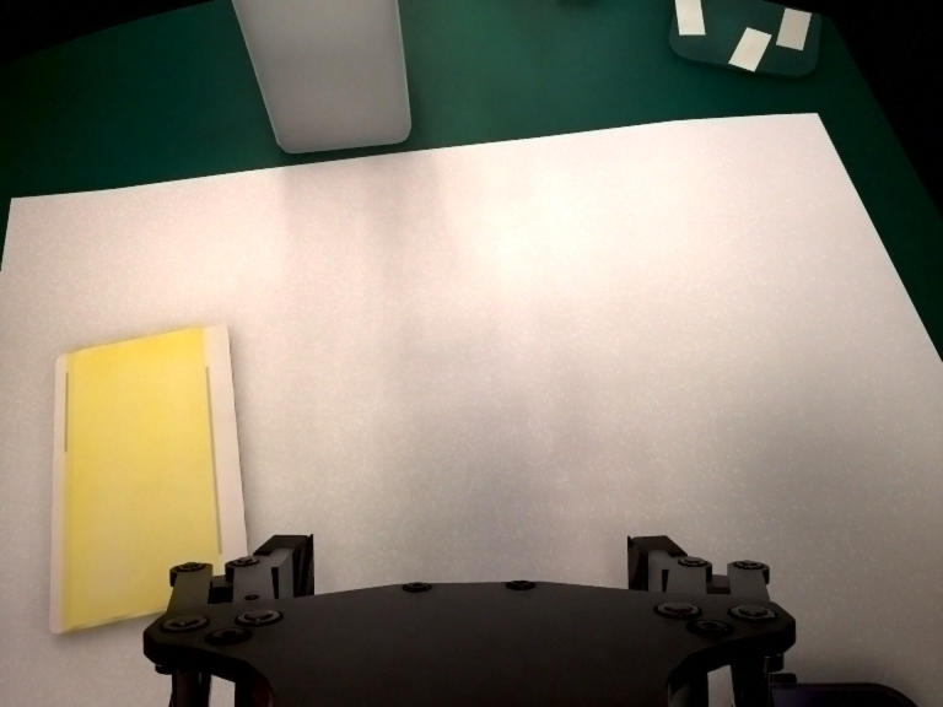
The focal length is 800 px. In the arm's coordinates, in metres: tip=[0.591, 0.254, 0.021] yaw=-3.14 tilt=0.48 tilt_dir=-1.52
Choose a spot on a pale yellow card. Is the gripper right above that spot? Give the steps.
Pale yellow card: at (113, 545)
Spot straight below the gripper: (474, 596)
Offset right in the picture ≈ -0.098 m
Offset up in the picture ≈ 0.013 m
Picture right, in the arm's axes = (cos(yaw), sin(yaw)) = (cos(-3.14), sin(-3.14)) = (-1.000, -0.002)
Picture up, in the arm's axes = (-sin(yaw), cos(yaw)) = (0.002, -1.000)
Move = offset right * picture right + offset up * picture up = -0.098 * (-1.000, -0.002) + 0.013 * (0.002, -1.000) = (0.098, -0.013) m
Target = tip + move = (0.591, 0.254) + (0.098, -0.013) = (0.689, 0.241) m
Length of the move = sqrt(0.098^2 + (-0.013)^2) = 0.099 m
Lined up (within 0.02 m)? 0.099 >= 0.02, so no
